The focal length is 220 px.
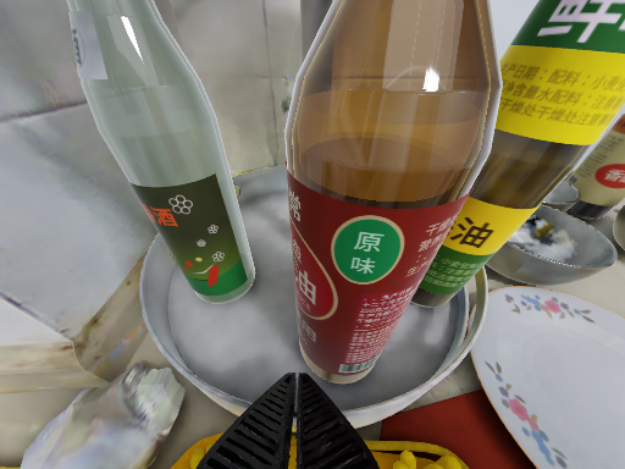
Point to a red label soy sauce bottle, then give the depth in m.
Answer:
(392, 189), 0.050 m

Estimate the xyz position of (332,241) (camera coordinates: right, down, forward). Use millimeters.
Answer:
(6, 2, 65)

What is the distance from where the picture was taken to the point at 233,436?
0.258 ft

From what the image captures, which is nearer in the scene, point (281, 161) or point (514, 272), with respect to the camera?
point (514, 272)

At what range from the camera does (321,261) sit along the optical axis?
0.242ft

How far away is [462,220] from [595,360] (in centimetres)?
17.7

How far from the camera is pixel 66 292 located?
0.468ft

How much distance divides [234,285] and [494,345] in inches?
8.53

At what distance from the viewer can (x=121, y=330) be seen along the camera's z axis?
166 millimetres

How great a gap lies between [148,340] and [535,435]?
0.285 metres

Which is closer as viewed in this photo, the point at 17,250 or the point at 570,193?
the point at 17,250

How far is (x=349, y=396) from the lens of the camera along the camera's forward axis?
145 mm

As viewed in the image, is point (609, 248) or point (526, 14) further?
point (526, 14)

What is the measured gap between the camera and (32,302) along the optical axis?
126 millimetres

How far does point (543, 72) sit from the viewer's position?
0.089m

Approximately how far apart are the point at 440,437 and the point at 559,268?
174 mm

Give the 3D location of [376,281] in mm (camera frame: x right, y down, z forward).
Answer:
(21, 15, 71)

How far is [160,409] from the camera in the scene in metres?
0.139

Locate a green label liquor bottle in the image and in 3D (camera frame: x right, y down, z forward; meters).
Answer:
[154, 126], at (-0.072, -0.049, 0.099)
